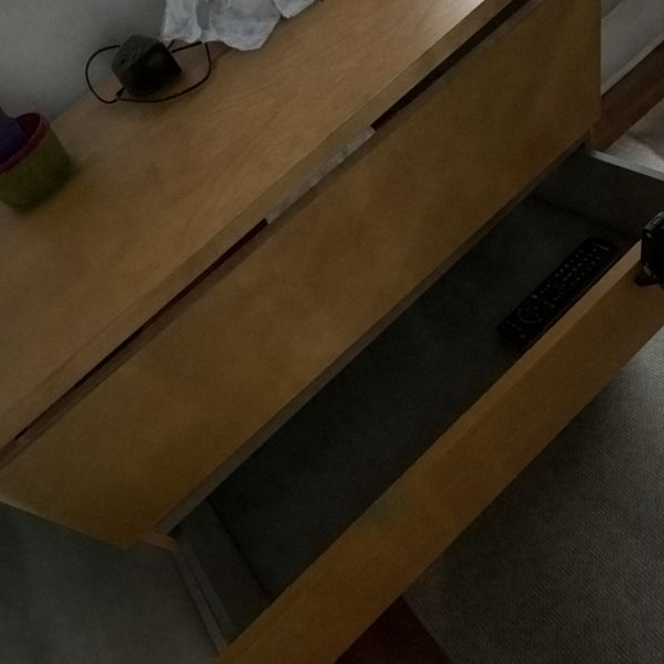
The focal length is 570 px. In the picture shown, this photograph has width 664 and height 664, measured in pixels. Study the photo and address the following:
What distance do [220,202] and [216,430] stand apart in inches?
10.13

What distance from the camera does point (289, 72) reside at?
2.003 ft

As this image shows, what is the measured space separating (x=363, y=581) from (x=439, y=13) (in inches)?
23.79

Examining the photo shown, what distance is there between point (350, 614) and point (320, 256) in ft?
1.383

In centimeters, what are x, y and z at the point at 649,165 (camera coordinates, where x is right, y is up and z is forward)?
(72.6, 38.1, 130.6)

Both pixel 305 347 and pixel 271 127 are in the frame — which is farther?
pixel 305 347

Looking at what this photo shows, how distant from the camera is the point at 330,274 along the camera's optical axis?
61.0cm

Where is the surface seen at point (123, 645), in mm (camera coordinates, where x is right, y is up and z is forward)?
(-253, -381, 686)

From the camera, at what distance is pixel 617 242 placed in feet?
2.814

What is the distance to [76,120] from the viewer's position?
2.544ft

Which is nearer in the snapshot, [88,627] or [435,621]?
[88,627]

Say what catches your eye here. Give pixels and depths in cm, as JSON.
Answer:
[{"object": "black remote control", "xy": [568, 276], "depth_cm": 82.4}, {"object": "bowl", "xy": [29, 121], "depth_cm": 69.9}, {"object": "white crumpled tissue paper", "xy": [252, 17], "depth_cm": 70.4}]

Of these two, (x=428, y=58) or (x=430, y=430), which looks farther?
(x=430, y=430)

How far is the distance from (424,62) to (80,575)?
0.718 metres

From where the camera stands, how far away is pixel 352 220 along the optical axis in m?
0.587

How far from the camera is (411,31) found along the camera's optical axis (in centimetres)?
55.8

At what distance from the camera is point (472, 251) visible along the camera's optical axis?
958 mm

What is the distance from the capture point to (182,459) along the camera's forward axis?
62.8cm
